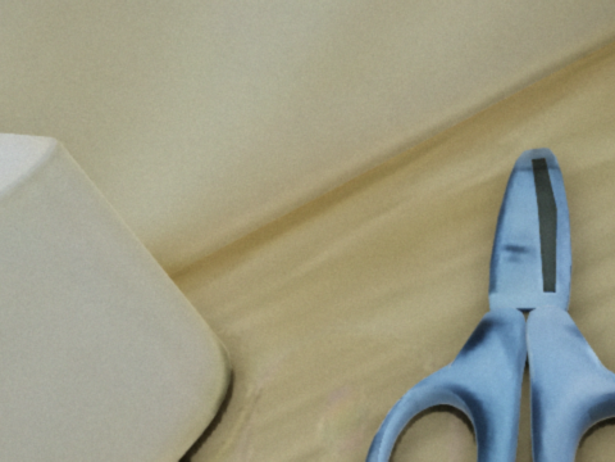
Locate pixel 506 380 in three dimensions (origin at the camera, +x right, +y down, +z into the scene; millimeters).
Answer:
(43, 33, 109)

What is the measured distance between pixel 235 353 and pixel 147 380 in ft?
0.134

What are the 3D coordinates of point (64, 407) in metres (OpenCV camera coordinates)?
(-0.053, 0.038, 0.114)

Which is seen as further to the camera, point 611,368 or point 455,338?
point 455,338

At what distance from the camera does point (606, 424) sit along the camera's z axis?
4.05 inches

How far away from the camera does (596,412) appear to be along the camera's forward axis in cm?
9.9

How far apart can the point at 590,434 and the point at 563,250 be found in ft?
0.160

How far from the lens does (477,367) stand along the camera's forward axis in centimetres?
11.5

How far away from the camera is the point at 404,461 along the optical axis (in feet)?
0.374

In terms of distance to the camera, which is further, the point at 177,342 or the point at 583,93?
the point at 583,93

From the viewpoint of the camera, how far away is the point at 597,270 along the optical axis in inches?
5.25

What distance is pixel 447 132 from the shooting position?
0.221 m

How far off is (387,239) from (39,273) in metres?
0.110

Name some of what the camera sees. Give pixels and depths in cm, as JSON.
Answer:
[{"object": "light blue scissors", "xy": [578, 403], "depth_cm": 10.0}]

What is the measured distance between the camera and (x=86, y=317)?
0.375 ft

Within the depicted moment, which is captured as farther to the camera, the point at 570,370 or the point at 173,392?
the point at 173,392

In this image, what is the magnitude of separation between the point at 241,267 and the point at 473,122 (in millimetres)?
117

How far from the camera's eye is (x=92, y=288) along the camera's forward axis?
0.377ft
